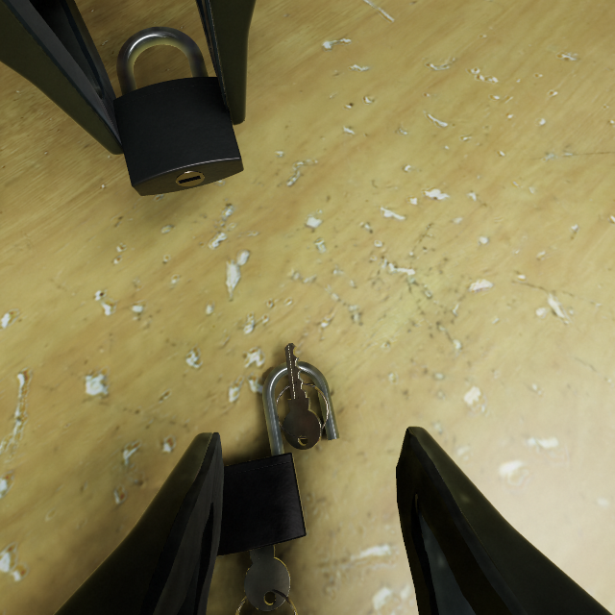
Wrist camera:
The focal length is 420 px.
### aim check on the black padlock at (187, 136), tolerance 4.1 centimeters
no

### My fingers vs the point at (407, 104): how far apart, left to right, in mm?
61 to the right

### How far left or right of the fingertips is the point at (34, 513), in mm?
102 to the left

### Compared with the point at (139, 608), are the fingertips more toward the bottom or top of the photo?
top

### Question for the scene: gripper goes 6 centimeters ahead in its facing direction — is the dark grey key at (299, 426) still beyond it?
no

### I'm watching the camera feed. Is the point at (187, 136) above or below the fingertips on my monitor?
above

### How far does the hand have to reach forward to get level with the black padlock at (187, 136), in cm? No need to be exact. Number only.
6

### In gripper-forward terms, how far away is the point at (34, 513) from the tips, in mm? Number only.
26

